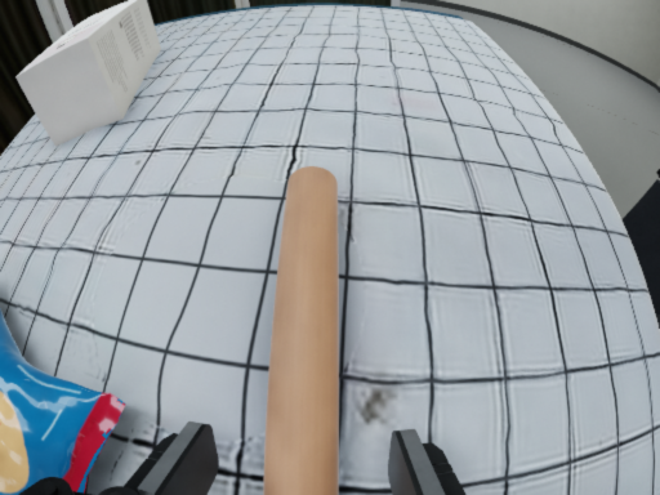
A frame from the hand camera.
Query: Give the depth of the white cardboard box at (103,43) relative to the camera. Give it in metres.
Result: 0.185 m
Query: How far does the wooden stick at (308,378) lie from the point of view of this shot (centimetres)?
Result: 9.7 cm
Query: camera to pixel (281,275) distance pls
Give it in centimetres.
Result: 12.3 cm
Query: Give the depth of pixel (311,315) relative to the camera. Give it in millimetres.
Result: 110 mm
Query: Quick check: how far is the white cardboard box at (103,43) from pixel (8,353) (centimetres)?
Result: 26.2 cm
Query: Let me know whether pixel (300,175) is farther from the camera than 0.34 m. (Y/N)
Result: N
